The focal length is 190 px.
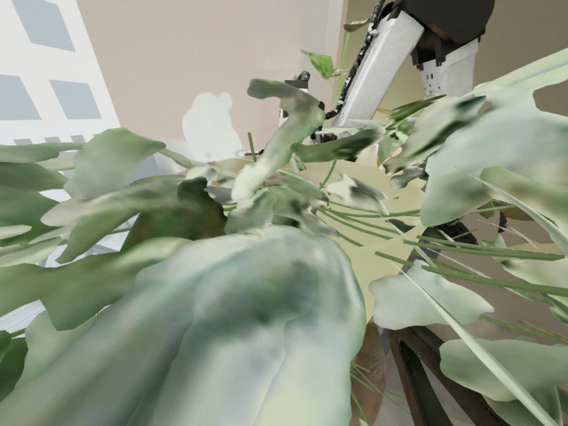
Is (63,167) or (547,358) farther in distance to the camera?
(63,167)

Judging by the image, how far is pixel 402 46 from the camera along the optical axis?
28.1cm

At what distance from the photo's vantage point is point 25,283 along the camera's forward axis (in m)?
0.027

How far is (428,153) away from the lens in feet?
0.233

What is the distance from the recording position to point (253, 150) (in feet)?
0.275

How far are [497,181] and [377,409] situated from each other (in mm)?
199

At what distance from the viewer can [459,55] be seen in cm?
28.4

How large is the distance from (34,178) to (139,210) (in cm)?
3.9

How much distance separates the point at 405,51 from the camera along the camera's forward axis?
28.4 cm

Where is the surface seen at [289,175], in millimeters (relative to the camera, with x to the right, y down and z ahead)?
(3, -16, 87)

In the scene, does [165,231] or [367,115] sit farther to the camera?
[367,115]

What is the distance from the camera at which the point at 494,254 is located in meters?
0.045

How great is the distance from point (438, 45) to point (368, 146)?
1.290ft

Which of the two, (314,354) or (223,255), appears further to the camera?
(223,255)

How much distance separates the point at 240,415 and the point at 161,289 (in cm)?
2.0

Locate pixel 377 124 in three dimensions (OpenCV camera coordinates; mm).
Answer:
(53, -49, 108)

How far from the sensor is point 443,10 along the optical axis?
0.825ft
